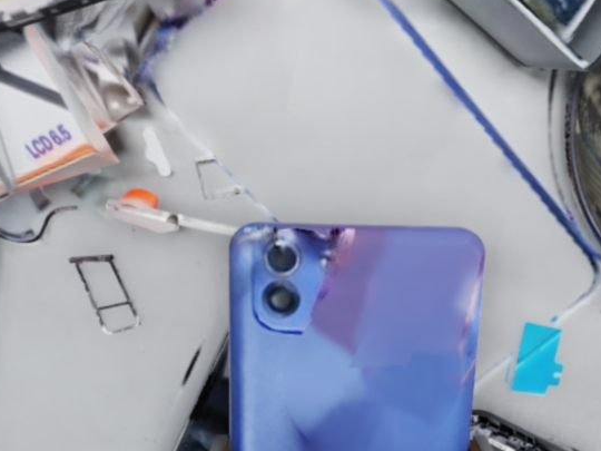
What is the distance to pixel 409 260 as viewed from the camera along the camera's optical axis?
142mm

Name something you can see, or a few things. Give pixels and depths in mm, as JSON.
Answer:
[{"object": "sim tray", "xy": [106, 257], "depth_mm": 184}, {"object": "blue film scrap", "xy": [529, 372], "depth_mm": 194}, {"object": "blue phone", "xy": [356, 325], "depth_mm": 146}, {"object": "white scrap", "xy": [157, 157], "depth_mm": 176}]

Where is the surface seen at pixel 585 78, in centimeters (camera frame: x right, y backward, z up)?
(9.3, -16.1, 4.8)

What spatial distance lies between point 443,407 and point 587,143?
3.84 inches

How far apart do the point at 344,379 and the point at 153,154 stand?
9.9 centimetres

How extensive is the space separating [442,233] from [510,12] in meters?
0.06

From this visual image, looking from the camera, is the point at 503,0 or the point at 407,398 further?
the point at 407,398

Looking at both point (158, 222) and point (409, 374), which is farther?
point (158, 222)

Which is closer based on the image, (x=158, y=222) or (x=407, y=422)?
(x=407, y=422)

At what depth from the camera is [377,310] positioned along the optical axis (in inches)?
5.71

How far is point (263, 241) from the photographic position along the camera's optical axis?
5.62 inches

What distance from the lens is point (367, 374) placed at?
0.486 feet

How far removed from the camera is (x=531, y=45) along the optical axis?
0.14m

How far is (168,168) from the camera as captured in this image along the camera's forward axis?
6.96 inches

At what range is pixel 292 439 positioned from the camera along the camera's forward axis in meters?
0.15

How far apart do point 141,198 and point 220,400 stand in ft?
0.26

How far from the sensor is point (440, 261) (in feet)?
0.47

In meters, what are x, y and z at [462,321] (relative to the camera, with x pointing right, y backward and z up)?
(0.048, -0.145, -0.028)
